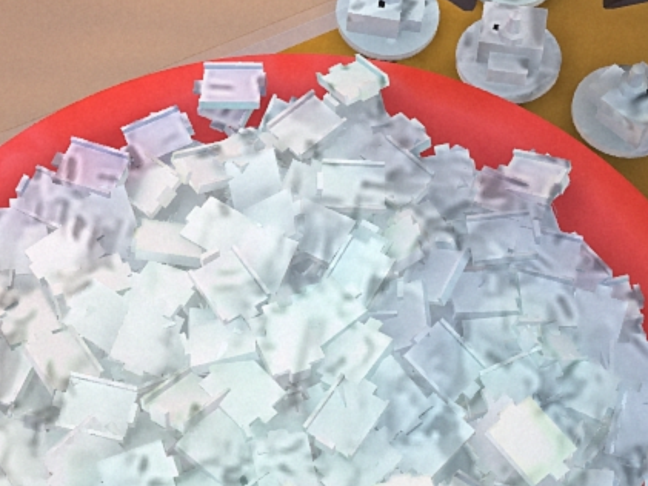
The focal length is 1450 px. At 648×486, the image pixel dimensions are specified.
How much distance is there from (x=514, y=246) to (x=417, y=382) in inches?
1.91

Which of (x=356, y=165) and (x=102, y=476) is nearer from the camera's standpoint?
(x=102, y=476)

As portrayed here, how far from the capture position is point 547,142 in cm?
40.9

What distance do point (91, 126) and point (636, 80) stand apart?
158mm

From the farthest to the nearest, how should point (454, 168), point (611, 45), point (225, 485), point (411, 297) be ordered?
point (611, 45), point (454, 168), point (411, 297), point (225, 485)

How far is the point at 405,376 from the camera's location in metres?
0.356

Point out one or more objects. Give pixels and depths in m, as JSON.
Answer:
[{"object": "white disc assembly", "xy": [488, 60], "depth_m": 0.440}]

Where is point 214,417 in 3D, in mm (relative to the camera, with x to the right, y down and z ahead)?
(-26, 42, 350)

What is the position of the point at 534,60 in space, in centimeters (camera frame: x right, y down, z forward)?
(6.4, -5.5, 44.2)

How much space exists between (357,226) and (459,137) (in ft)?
0.169

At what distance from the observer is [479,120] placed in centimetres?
41.4

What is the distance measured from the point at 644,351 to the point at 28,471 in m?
0.158

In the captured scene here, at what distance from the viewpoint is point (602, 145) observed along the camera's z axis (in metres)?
0.431

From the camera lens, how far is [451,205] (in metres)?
0.397

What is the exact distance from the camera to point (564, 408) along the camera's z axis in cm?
36.4

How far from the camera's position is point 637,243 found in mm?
393

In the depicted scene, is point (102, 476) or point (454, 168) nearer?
point (102, 476)

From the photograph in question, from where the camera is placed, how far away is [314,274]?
0.387m
